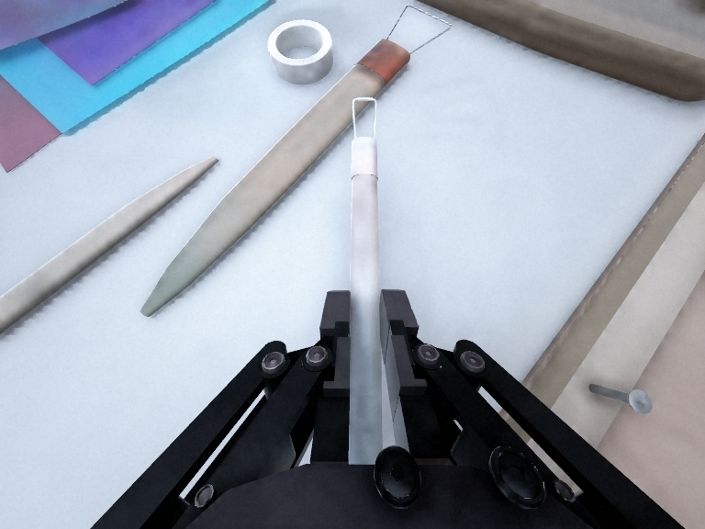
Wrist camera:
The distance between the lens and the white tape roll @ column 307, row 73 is 6.1 inches.
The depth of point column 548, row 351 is 4.4 inches.
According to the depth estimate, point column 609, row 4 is 5.8 inches from the camera.
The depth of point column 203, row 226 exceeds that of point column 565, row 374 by 1.1 inches.
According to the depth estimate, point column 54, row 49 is 6.6 inches from the camera.
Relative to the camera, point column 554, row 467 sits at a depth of 3.4 inches.
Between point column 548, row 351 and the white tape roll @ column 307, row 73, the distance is 8.9 inches.
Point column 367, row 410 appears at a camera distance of 2.8 inches.
